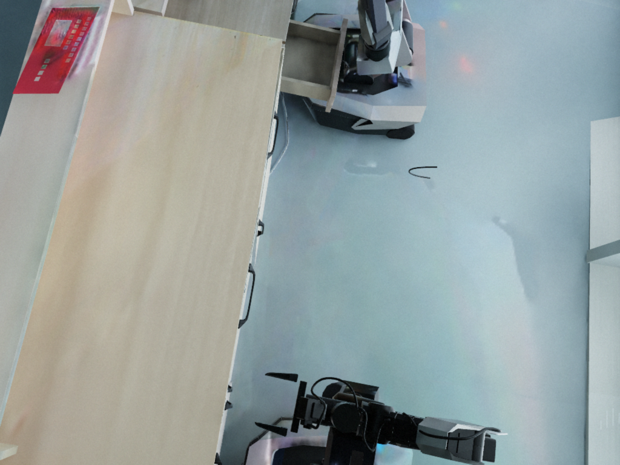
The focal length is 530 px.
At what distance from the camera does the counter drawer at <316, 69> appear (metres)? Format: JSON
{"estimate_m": 1.89}

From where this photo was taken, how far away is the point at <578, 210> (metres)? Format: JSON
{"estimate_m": 2.57}

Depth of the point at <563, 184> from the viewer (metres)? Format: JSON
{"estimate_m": 2.60}

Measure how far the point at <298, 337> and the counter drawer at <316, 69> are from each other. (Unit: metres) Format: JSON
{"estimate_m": 1.09}

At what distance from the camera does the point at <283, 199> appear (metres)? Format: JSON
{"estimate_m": 2.40}

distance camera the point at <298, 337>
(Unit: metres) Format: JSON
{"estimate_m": 2.27}

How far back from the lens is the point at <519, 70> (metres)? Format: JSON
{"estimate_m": 2.71}

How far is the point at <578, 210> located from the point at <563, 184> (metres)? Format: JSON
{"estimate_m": 0.14}

